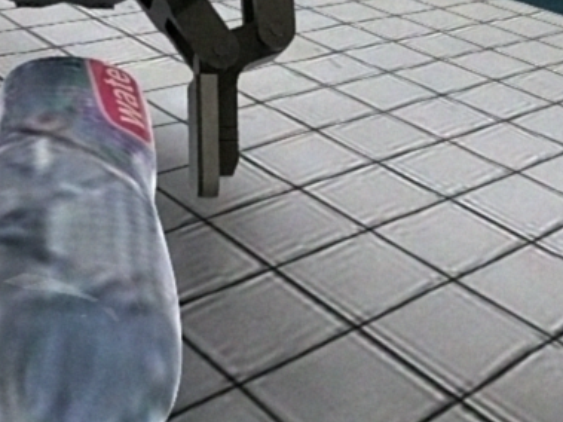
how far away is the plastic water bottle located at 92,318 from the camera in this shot 166 mm.
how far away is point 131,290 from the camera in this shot 172 mm.
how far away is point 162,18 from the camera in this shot 261 mm.
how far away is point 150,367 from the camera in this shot 174 mm.
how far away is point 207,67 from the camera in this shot 256 mm.
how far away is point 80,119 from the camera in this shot 246 mm.
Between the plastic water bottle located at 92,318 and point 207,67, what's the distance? 113 mm.
